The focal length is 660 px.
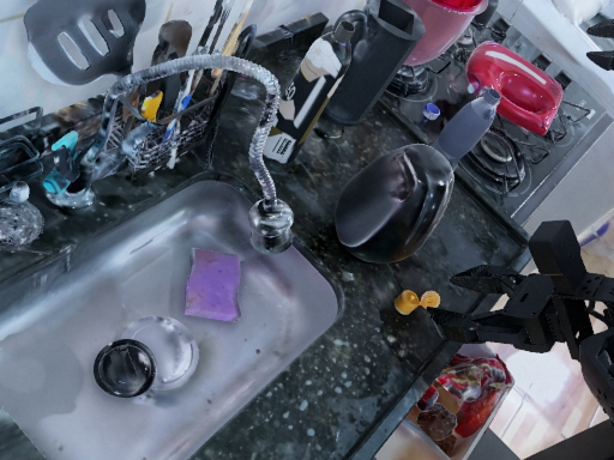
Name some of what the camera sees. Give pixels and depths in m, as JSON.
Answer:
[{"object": "slotted turner", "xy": [41, 25], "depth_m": 0.659}, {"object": "chrome flexible tap", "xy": [272, 225], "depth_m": 0.714}]

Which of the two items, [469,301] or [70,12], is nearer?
[70,12]

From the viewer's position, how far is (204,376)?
905 mm

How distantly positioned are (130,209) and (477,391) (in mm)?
574

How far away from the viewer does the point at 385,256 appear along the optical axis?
0.918 metres

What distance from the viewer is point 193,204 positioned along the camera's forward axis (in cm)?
100.2

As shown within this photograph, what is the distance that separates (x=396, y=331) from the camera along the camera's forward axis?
0.938 metres

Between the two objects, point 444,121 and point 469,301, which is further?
point 444,121

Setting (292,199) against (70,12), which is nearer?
(70,12)

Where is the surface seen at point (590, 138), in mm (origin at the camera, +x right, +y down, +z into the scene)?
(647, -209, 1517)

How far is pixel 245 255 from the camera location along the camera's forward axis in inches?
40.49

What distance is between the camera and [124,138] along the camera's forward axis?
2.665 feet

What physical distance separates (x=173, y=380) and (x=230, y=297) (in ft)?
0.493

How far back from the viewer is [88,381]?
0.835 meters

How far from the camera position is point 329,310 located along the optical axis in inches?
37.84

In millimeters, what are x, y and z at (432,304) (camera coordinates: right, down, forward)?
(177, 106, 940)

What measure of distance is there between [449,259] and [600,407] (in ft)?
5.436

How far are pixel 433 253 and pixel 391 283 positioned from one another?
117mm
